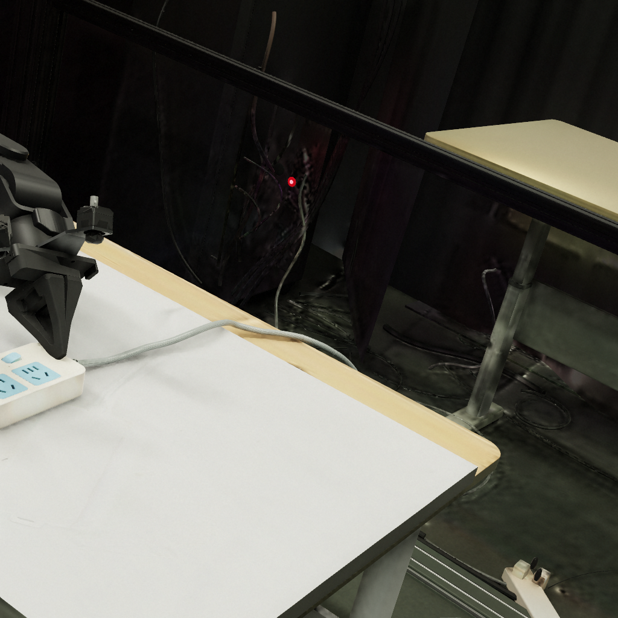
Distance from camera to pixel [270, 154] minus distance to pixel [343, 595]: what is it, in meters? Round it.
Answer: by 0.7 m
Pixel [519, 296] is how far from the camera, in meters? Round it.
Answer: Somewhere near 2.4 m.
Pixel [525, 509] — depth, in meters? Round it.
Answer: 2.3 m or so.
Give me the direct distance from pixel [270, 154] to pixel [343, 595]. In meters, please. Round it.
Answer: Best guess: 1.2 m.
Depth reading at pixel [268, 103], in meters? Round it.
Answer: Depth: 2.5 m.
what is distance of pixel [545, 434] to the camera
In meters, please. Round it.
Answer: Roughly 2.6 m from the viewpoint.
Checking: how far is pixel [567, 143] from my camera right now, in meters? Round it.
Answer: Roughly 2.3 m from the viewpoint.
distance from pixel [519, 296] to pixel [268, 103], in meters? Round it.
Answer: Approximately 0.7 m.
